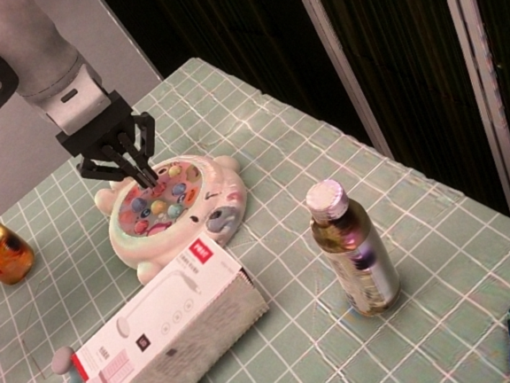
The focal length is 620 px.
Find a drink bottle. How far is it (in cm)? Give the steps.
Pixel: (348, 254)
Edge pixels: (334, 271), (383, 243)
Apparent size = √((383 − 334)² + (271 − 243)²) = 56 px
Actual size ≈ 5.9 cm
Depth = focal length × actual size / apparent size = 620 × 5.9 / 56 = 65.3 cm
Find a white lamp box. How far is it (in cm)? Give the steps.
Pixel: (181, 325)
Edge pixels: (135, 295), (208, 371)
Apparent size = √((208 − 135)² + (371 − 295)²) = 105 px
Actual size ≈ 12.6 cm
Depth = focal length × actual size / apparent size = 620 × 12.6 / 105 = 74.4 cm
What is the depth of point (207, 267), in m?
0.732
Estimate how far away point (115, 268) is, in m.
0.923
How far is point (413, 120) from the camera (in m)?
1.202
